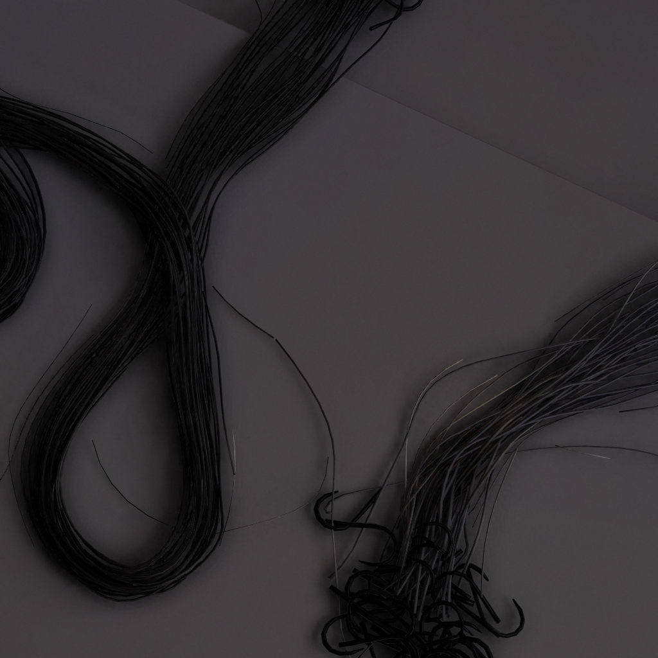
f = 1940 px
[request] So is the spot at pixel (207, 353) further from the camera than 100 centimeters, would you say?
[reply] No
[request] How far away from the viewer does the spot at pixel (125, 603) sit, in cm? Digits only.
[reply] 42.2
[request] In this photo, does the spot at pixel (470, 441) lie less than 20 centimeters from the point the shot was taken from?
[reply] No
